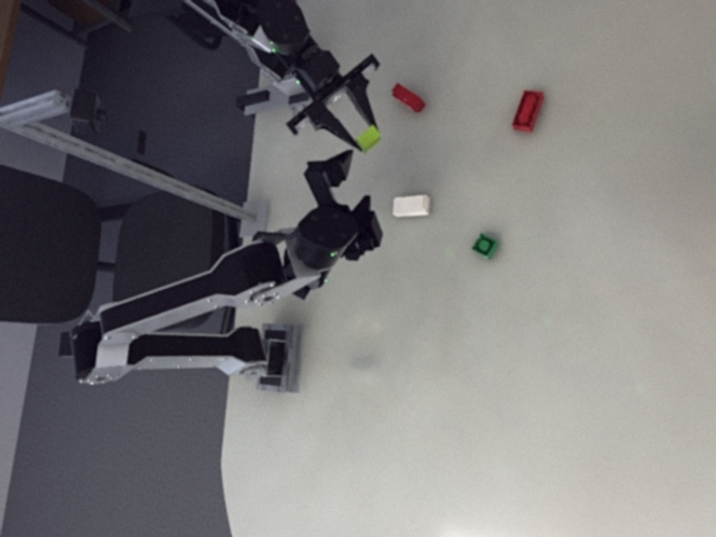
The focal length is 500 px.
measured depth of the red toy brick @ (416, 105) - 94.4 cm
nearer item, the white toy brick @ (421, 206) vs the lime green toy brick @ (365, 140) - the lime green toy brick
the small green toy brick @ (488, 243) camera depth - 82.6 cm
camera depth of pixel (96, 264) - 167.0 cm
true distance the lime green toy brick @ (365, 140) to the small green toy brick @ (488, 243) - 26.6 cm
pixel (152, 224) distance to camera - 170.6 cm
